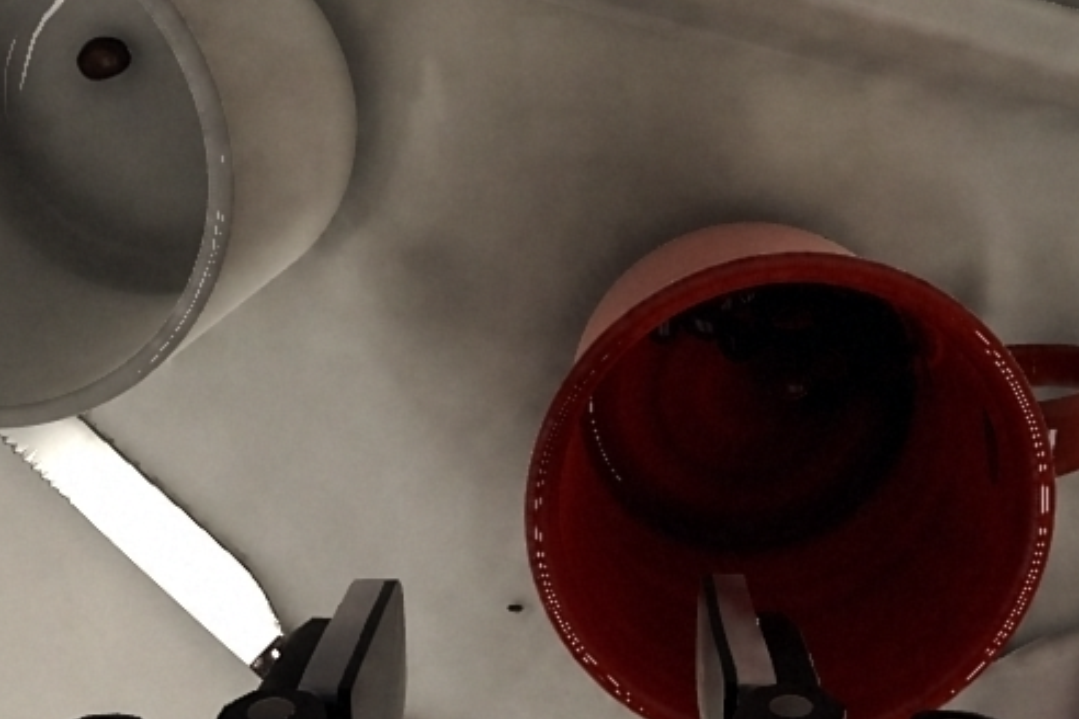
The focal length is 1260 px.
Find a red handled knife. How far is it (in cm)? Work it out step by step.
Pixel: (244, 619)
Edge pixels: (127, 555), (176, 502)
Apparent span = sqrt((176 - 127)^2 + (555 - 502)^2) = 72 px
Physical span: about 1.7 cm
Depth = focal length * physical span / apparent span = 1260 * 1.7 / 72 = 29.8 cm
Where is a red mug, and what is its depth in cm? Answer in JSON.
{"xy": [862, 562], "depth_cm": 27.4}
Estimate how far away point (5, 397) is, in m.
0.197
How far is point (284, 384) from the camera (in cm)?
29.1
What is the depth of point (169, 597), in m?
0.308
